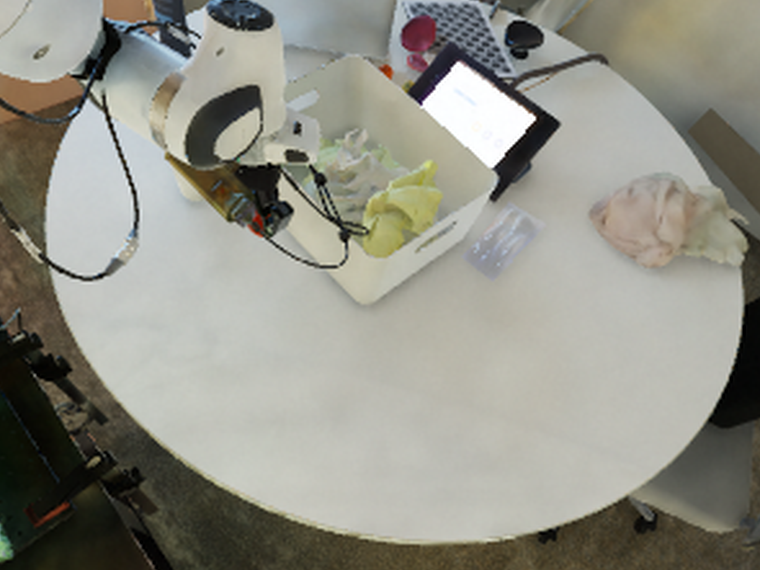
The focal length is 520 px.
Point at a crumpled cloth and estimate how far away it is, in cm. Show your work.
Pixel: (640, 225)
Endpoints: (667, 173), (669, 261)
Span in pixels = √((669 − 667)² + (261 − 173)²) = 88 px
Real span ≈ 18.2 cm
Distance = focal length × real span / span in pixels = 520 × 18.2 / 88 = 107.5 cm
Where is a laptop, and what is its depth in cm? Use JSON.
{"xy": [313, 6], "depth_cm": 110.9}
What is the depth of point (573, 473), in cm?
83.6
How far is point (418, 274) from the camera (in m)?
0.97
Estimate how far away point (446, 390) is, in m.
0.87
